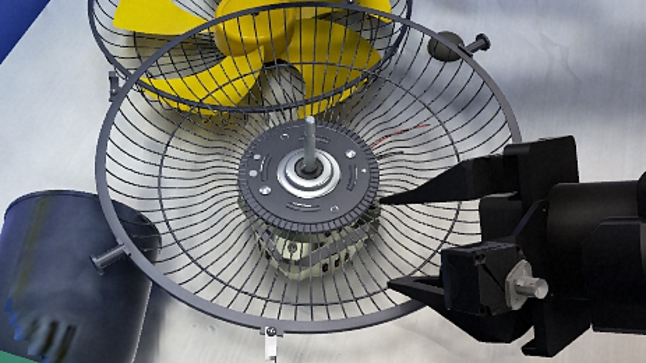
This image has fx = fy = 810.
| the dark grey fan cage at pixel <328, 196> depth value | 0.586 m |
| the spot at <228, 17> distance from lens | 0.639 m |
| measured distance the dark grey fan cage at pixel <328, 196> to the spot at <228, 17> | 0.171 m |
